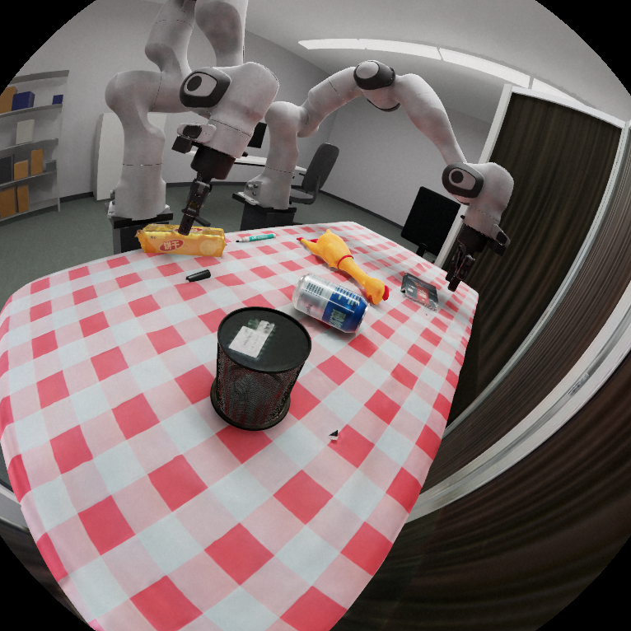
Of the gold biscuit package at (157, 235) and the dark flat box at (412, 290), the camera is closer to the gold biscuit package.
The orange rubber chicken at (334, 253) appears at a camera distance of 59.1 centimetres.
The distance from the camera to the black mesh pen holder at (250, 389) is 20.7 centimetres.
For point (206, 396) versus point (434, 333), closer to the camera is point (206, 396).
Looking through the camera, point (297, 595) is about 12.2 centimetres away.
